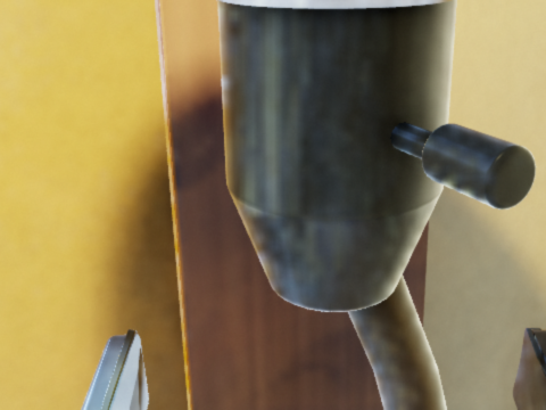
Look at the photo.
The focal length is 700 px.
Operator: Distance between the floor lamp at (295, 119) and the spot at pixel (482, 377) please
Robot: ~23 inches
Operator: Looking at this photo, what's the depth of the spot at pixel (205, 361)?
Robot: ~19 inches
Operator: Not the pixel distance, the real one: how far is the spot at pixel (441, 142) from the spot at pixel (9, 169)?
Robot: ~13 inches
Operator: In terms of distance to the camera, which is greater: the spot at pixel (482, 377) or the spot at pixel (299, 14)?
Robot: the spot at pixel (482, 377)
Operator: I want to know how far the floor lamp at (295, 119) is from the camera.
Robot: ~5 inches
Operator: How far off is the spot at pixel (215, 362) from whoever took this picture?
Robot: ~19 inches
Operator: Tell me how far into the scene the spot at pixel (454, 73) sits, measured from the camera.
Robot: ~20 inches
